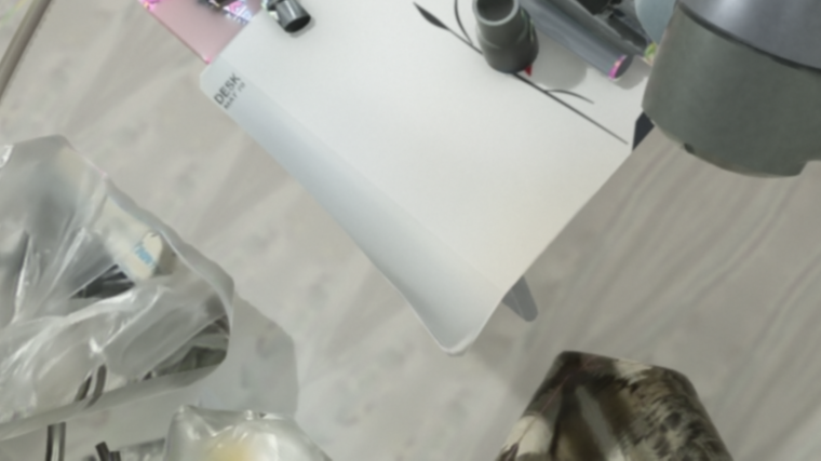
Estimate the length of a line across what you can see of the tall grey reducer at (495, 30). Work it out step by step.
Physical span ≈ 4.3 cm
Edge pixels: (476, 37), (531, 19)
Apparent span = √((531 − 476)² + (37 − 19)²) = 58 px
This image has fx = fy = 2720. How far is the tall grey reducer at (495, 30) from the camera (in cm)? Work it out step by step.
Distance = focal length × physical span ÷ apparent span = 2720 × 4.3 ÷ 58 = 201.7 cm
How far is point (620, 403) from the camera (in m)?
2.09
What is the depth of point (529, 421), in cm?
211.0
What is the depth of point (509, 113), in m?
2.02
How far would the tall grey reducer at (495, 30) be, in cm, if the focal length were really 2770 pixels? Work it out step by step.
Distance = focal length × physical span ÷ apparent span = 2770 × 4.3 ÷ 58 = 205.4 cm
